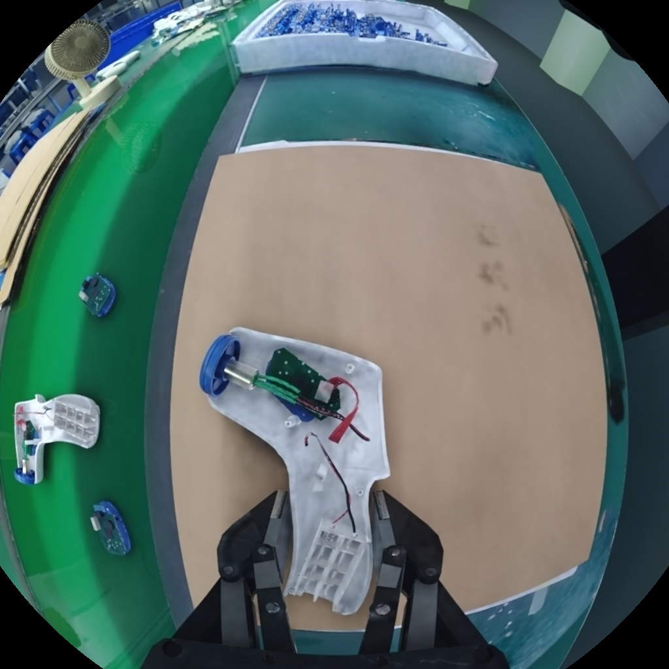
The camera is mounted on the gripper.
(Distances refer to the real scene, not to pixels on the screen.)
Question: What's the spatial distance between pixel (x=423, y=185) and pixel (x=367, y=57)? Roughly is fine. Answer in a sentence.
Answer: The distance of pixel (x=423, y=185) from pixel (x=367, y=57) is about 23 cm.

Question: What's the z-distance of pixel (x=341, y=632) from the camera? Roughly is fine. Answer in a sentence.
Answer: From the viewpoint of this photo, pixel (x=341, y=632) is 11 cm away.

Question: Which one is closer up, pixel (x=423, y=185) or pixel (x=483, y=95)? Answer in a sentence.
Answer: In this photo, of pixel (x=423, y=185) and pixel (x=483, y=95), the one closer to the camera is pixel (x=423, y=185).

